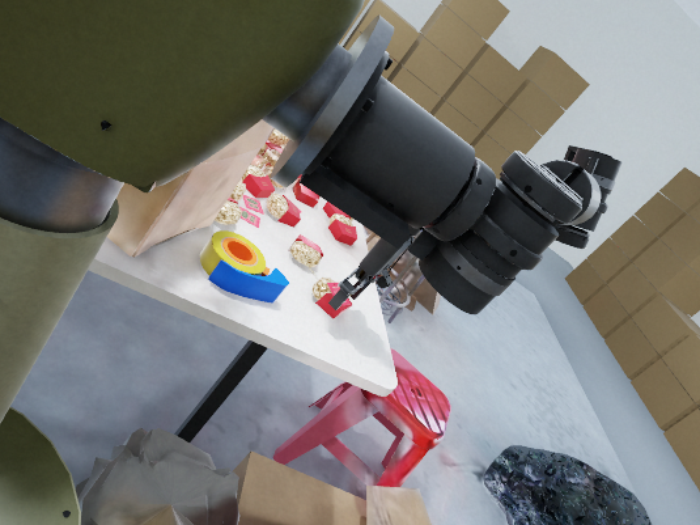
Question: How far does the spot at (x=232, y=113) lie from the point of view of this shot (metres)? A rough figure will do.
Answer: Roughly 0.4 metres

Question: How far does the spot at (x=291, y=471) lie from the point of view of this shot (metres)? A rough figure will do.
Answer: Roughly 1.5 metres

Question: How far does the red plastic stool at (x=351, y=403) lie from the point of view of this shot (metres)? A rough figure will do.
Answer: Roughly 1.6 metres

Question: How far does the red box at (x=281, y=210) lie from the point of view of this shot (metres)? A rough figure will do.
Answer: Roughly 1.3 metres

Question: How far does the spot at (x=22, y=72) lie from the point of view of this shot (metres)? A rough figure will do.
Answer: Roughly 0.4 metres

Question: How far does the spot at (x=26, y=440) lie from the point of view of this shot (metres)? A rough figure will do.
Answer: Roughly 1.0 metres

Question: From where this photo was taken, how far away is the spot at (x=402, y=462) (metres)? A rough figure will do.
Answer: Roughly 1.6 metres

